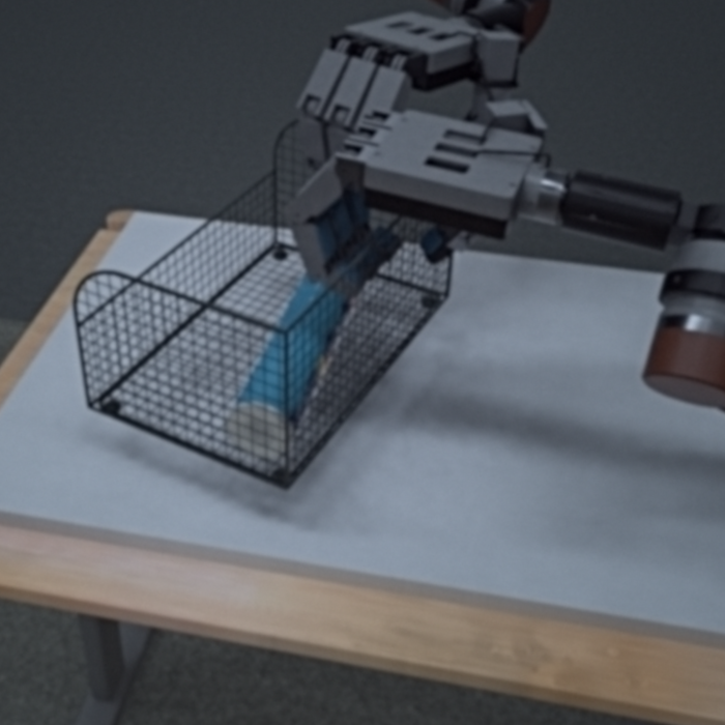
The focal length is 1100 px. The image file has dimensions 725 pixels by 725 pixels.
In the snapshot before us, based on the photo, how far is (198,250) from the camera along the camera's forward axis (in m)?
1.253

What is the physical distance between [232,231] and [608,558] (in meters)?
0.604

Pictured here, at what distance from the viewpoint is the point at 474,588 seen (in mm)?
878

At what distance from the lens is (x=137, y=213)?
131.1 centimetres

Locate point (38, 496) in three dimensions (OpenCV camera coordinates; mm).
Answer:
(-278, 115, 935)

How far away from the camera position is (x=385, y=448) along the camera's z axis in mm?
1002

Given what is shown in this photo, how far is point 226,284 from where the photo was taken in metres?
1.108

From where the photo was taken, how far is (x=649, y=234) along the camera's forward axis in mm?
801

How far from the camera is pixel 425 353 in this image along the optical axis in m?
1.116

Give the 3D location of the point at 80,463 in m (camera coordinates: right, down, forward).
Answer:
(-0.251, 0.090, 0.969)

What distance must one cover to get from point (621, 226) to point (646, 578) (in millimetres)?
288

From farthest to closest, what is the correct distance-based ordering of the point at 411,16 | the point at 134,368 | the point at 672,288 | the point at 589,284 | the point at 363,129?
1. the point at 589,284
2. the point at 411,16
3. the point at 134,368
4. the point at 363,129
5. the point at 672,288

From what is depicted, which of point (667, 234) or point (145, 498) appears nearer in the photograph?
point (667, 234)

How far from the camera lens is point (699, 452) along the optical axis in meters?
1.017

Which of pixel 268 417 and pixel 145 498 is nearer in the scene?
pixel 268 417

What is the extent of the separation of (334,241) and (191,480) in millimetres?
245

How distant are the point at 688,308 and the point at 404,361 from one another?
384mm

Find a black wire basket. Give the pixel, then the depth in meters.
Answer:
[426,299], 1.052 meters
